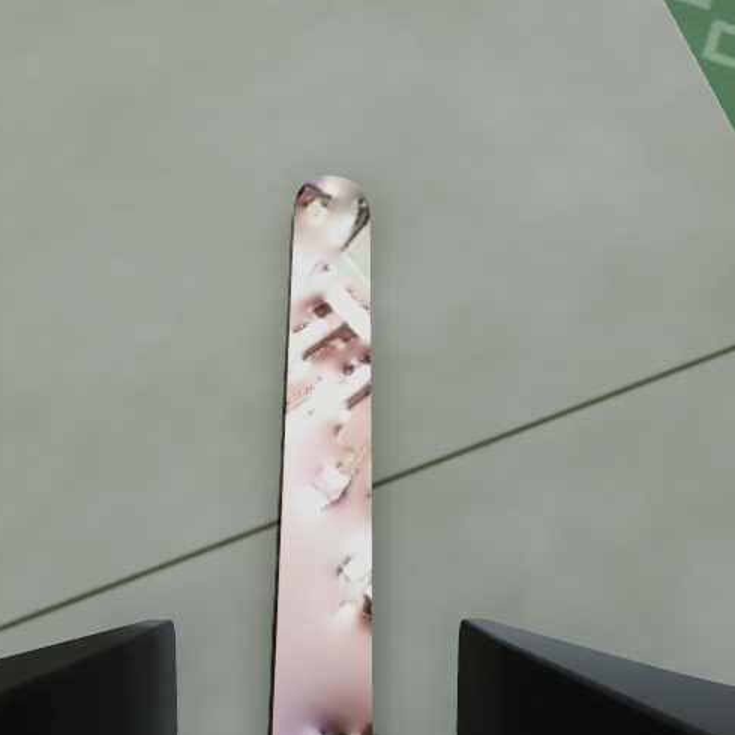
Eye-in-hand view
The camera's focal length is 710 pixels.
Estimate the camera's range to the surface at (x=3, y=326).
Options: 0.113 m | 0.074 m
0.113 m
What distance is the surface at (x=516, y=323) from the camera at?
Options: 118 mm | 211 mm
118 mm
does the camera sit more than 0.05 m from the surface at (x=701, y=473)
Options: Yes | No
Yes
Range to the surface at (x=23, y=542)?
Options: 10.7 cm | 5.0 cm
10.7 cm
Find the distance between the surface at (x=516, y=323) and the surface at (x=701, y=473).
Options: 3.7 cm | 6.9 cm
3.7 cm
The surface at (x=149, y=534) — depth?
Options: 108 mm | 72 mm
108 mm
